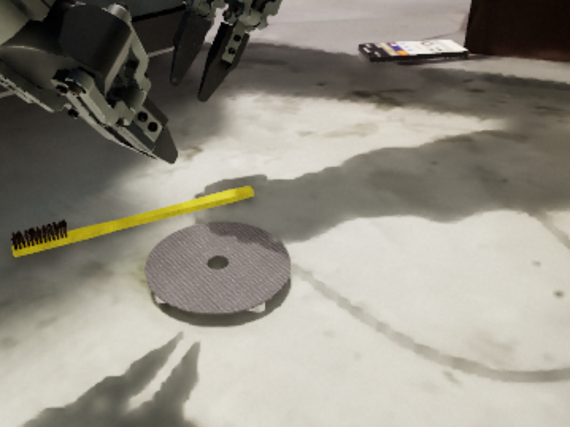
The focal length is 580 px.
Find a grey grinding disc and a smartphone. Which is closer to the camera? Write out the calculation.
Grey grinding disc: pixel (167, 272), depth ≈ 41.4 cm
Smartphone: pixel (373, 50), depth ≈ 83.1 cm
Compare the depths: 41.4 < 83.1
Closer: grey grinding disc
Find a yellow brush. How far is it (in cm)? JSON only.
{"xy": [181, 208], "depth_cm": 49.2}
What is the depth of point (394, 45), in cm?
84.6
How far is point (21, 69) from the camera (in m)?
0.264
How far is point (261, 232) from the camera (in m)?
0.451
